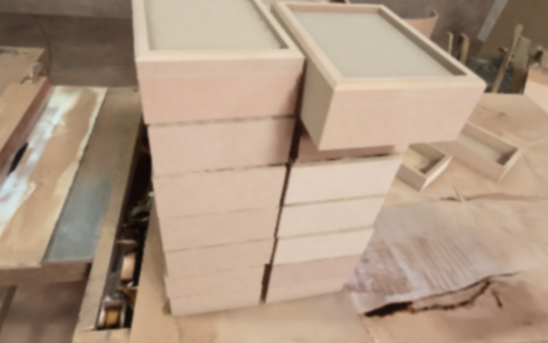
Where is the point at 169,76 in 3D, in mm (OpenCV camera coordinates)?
(-78, -70, 266)

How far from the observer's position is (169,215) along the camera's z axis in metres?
0.364

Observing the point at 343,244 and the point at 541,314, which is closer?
the point at 343,244

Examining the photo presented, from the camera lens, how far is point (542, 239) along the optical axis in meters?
0.732

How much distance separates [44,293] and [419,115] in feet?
4.843

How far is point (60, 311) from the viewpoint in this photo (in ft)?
4.109

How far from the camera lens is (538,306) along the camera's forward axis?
24.17 inches

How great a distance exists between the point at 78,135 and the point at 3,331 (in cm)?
87.4

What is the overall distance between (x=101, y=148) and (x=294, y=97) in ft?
2.026

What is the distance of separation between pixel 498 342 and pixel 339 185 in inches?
15.73

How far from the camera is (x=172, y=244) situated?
0.394 metres

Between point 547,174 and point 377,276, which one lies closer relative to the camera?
point 377,276

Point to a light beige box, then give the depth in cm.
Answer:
(182,54), 26.1 cm

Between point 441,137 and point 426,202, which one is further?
point 426,202

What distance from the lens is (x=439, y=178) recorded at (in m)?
0.837

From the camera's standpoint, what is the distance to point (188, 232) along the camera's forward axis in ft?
1.269

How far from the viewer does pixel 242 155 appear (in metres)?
0.339

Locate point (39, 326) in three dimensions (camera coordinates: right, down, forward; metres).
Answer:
(-0.811, 0.534, 1.206)
